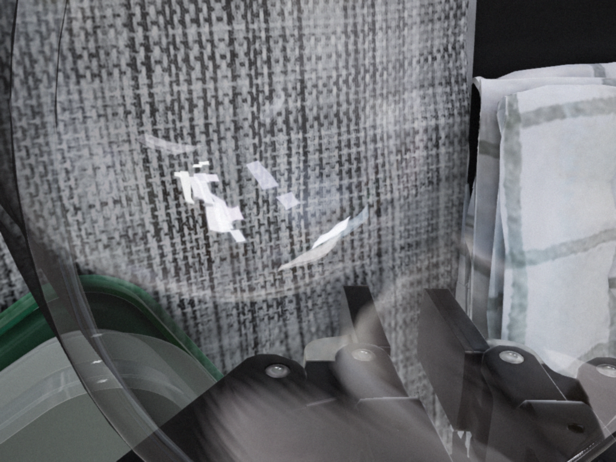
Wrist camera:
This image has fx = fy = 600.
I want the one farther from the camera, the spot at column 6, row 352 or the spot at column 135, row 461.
The spot at column 6, row 352.
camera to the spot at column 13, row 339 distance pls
13 cm.
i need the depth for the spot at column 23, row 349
14 cm.
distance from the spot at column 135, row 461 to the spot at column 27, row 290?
7 cm.
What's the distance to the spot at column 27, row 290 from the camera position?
14 cm.
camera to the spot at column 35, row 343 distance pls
14 cm.
